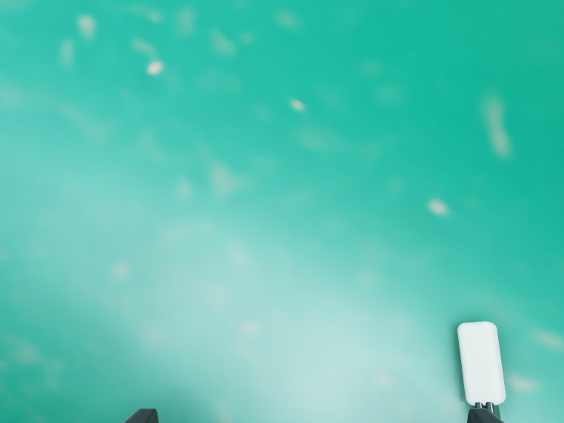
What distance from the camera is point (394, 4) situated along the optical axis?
17.9 cm

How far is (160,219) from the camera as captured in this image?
16.6 cm

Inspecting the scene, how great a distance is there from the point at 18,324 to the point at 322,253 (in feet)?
0.26

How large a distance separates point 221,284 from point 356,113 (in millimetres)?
58

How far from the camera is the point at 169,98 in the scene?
0.17m

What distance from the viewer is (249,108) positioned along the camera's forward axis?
17.3 cm

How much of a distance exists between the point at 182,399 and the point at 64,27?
0.11 m

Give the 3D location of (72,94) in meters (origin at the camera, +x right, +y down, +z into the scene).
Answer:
(-0.058, -0.032, 0.176)

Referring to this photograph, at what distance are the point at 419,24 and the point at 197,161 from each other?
73 millimetres

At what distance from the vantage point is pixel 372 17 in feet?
0.58

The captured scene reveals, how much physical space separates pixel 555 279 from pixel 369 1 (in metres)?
0.09

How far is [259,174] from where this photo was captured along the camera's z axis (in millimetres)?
168

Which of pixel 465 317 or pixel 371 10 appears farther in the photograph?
pixel 371 10

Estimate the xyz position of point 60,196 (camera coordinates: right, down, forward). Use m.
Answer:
(-0.059, -0.004, 0.169)

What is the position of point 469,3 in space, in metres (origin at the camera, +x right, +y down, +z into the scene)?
(0.053, -0.059, 0.178)

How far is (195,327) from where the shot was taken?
0.523ft

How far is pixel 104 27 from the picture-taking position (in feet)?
0.59

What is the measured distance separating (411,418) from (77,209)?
100 mm

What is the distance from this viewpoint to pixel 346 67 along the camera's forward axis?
17.5 centimetres
